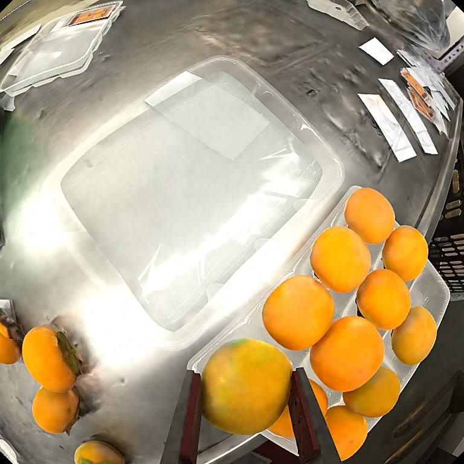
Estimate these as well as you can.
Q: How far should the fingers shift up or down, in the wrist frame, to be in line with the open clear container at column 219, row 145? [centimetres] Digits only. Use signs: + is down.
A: -12.2
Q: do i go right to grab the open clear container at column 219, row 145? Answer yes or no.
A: No
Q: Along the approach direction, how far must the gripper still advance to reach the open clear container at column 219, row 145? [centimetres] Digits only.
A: 12.1
